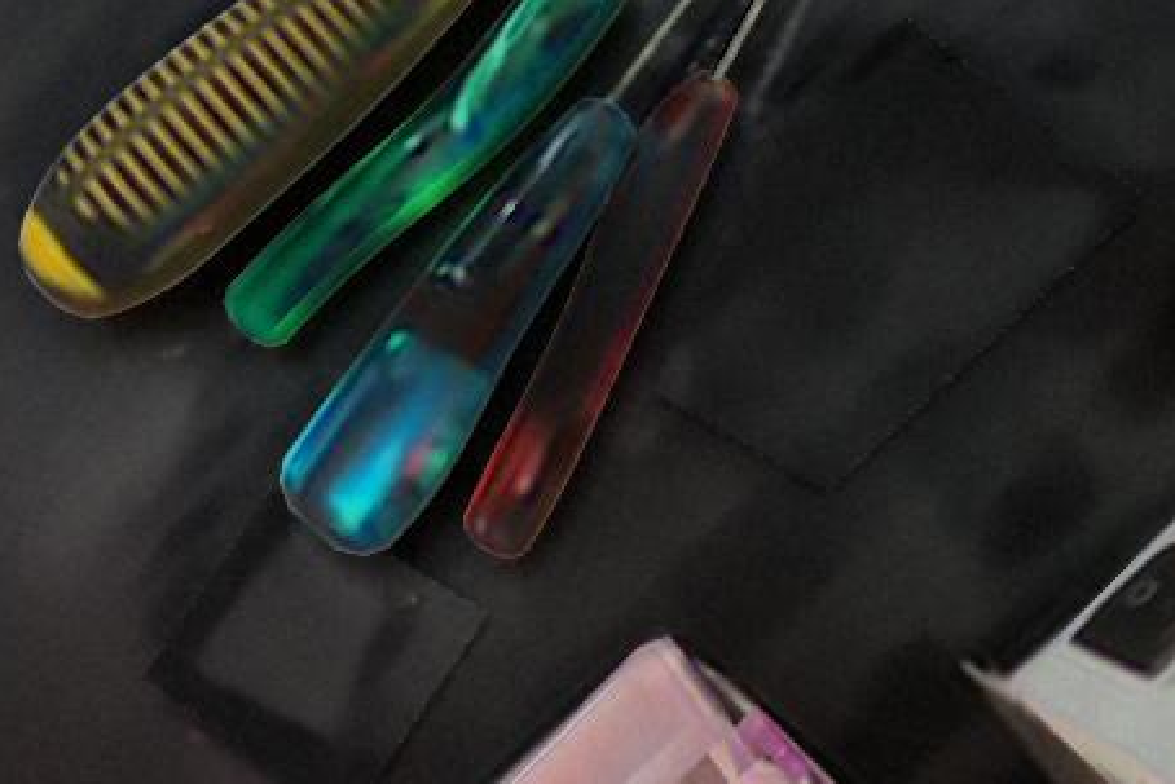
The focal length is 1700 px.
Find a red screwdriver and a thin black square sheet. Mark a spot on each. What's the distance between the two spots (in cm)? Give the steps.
Red screwdriver: at (609, 288), depth ≈ 18.6 cm
Thin black square sheet: at (267, 648), depth ≈ 19.1 cm
Difference across the image ≈ 5.5 cm
Depth difference = 19.1 - 18.6 = 0.5 cm
Straight-line distance = sqrt(difference across the image^2 + depth difference^2) = sqrt(5.5^2 + 0.5^2) = 5.5 cm
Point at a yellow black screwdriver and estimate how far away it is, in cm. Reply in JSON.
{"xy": [234, 94], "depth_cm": 17.9}
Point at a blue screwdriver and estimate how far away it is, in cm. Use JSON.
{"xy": [381, 451], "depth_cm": 17.9}
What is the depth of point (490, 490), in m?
0.186
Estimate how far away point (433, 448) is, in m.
0.180
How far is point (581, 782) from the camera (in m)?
0.161
